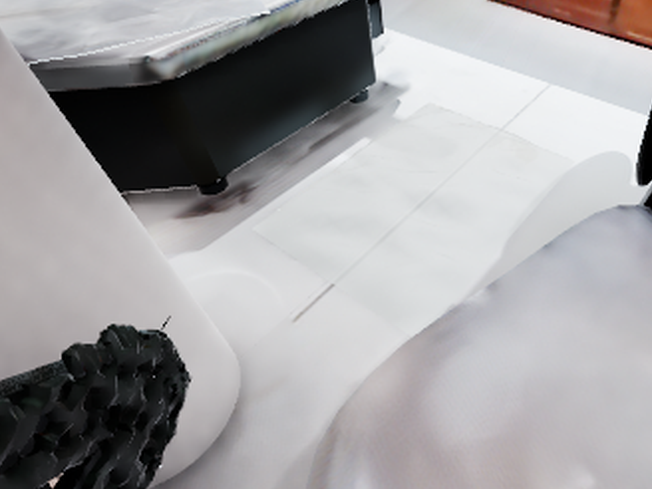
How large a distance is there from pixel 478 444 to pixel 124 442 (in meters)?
0.21

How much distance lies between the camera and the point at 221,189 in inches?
19.93

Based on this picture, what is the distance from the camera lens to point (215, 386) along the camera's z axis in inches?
12.54

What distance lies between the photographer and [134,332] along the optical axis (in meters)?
0.08

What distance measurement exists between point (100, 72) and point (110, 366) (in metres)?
0.37

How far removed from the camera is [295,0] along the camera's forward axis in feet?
1.41

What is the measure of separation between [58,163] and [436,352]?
19.7cm

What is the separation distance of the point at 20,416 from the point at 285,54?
456mm

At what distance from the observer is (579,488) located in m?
0.21

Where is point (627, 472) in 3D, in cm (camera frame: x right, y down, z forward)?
(15.4, 11.7, 20.4)

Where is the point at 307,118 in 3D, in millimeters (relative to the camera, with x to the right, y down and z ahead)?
(-10, -140, 529)

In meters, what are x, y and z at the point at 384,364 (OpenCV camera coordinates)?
(0.039, 0.071, 0.273)

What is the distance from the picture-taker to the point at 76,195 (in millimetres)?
215

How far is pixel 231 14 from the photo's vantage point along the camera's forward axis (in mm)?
413

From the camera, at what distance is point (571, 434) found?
0.23 meters

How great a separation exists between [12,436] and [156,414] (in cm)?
2.5

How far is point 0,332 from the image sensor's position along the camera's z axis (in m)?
0.21

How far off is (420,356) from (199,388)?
0.13m
